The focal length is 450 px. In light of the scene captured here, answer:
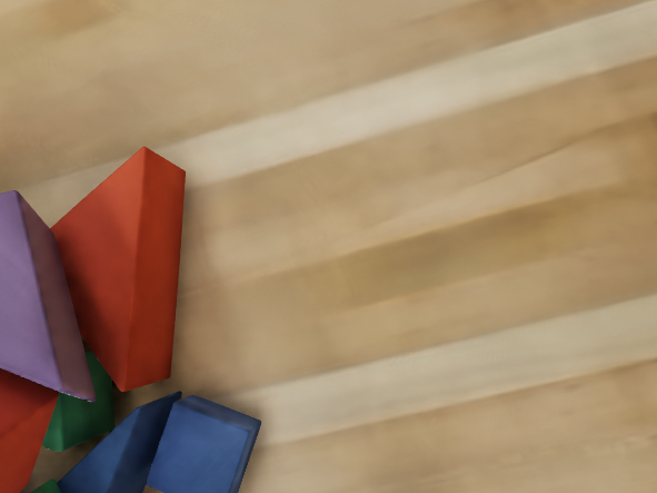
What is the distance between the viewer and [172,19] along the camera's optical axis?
25.1 centimetres

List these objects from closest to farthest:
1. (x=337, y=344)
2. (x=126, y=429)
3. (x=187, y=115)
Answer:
(x=126, y=429) < (x=337, y=344) < (x=187, y=115)

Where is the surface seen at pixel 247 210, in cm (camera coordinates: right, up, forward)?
(-4.0, 1.8, 23.0)

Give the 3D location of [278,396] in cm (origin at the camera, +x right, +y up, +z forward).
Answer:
(-2.3, -7.1, 21.5)

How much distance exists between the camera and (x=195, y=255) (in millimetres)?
231

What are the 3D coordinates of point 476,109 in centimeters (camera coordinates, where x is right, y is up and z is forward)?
(7.2, 6.6, 21.6)

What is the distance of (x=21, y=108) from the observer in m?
0.26

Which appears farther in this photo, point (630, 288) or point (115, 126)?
point (115, 126)

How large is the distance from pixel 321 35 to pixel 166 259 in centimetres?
13.8

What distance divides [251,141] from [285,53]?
4.9cm

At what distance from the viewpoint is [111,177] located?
0.662 feet

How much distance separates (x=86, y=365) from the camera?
180mm

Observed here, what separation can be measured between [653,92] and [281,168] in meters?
0.18

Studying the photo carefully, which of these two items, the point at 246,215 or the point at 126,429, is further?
the point at 246,215

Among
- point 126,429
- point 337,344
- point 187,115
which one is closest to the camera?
point 126,429

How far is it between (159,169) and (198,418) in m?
0.11

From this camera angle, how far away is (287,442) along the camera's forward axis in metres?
0.21

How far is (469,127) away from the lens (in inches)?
8.50

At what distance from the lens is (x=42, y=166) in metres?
0.25

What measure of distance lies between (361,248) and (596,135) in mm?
121

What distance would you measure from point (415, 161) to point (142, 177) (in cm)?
12.4

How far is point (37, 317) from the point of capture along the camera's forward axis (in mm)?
153

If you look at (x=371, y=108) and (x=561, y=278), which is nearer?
(x=561, y=278)
